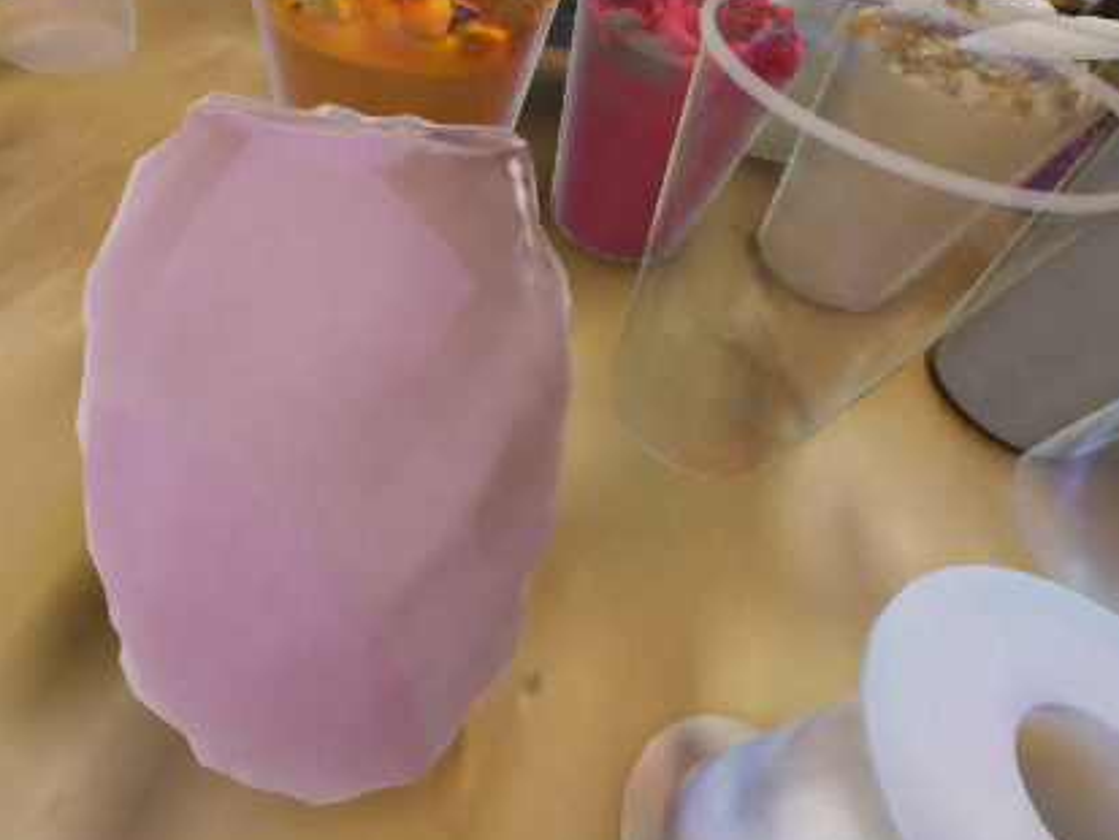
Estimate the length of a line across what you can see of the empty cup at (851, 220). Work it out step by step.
Real size ≈ 8.7 cm
Edge pixels: (701, 6), (935, 340)
Apparent size = √((935 − 701)² + (340 − 6)²) = 408 px
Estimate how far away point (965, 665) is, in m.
0.087
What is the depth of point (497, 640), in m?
0.103
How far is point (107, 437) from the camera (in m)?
0.084
